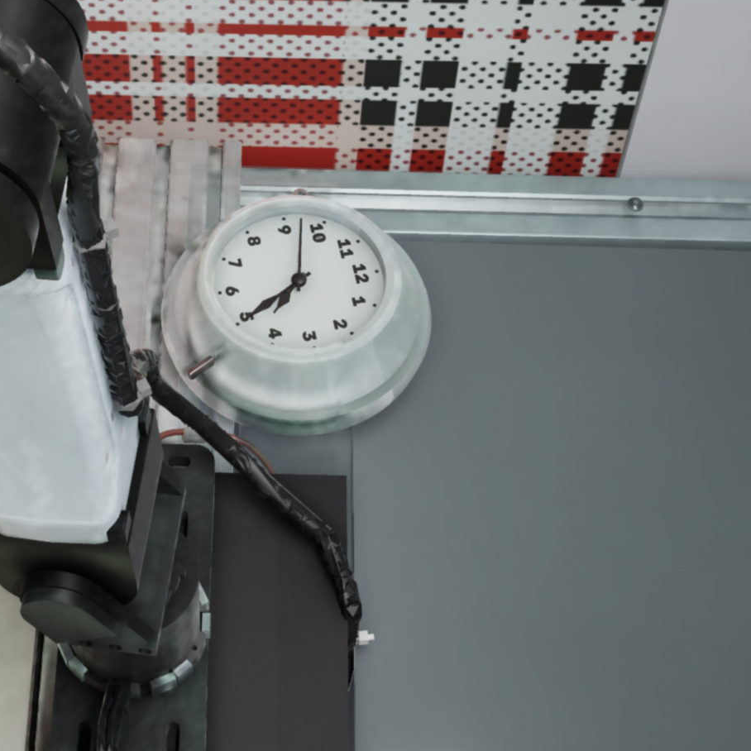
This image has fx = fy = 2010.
For my lab report, what is the width of the white clock?
1: 131 mm
2: 311 mm
3: 202 mm
1: 131 mm
